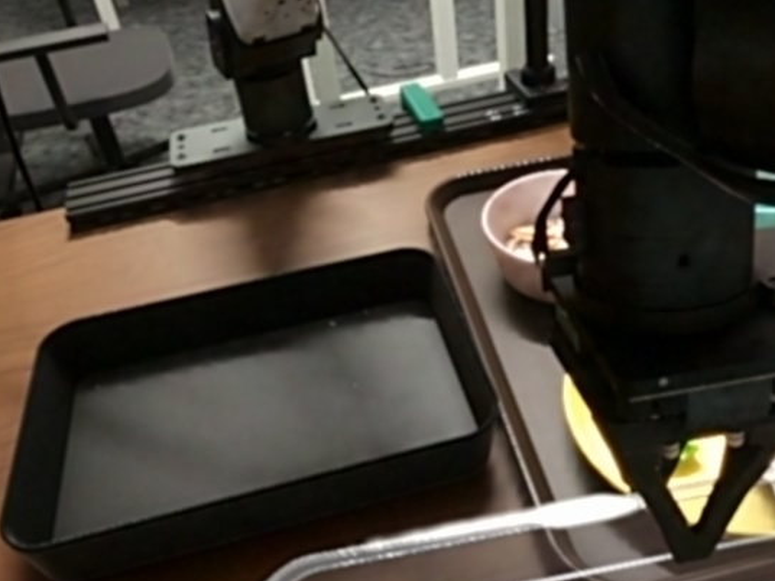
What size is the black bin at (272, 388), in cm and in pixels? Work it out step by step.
Physical size ≈ 27.6 cm
Edges: (10, 468), (475, 343)
Size in pixels = √((475 − 10)² + (468 − 343)²) = 482 px
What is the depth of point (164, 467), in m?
0.48
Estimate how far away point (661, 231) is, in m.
0.23
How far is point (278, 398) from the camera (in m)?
0.52
